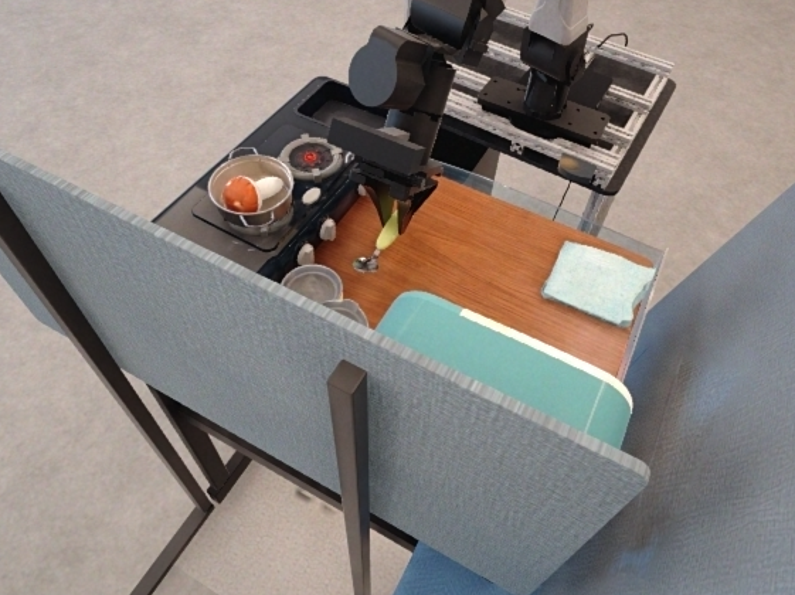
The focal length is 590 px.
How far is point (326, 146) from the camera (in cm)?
79.7
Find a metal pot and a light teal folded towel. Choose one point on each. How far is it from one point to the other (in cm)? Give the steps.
Metal pot: at (272, 204), depth: about 71.5 cm
Light teal folded towel: at (584, 282), depth: about 73.1 cm
Gap across the image: about 39.1 cm
Depth gap = 73.1 - 71.5 = 1.6 cm
Straight-line distance = sqrt(gap across the image^2 + depth gap^2) = sqrt(39.1^2 + 1.6^2) = 39.1 cm
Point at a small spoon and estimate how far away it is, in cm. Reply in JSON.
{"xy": [359, 267], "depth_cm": 69.2}
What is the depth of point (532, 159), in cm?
93.9
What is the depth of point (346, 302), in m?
0.605
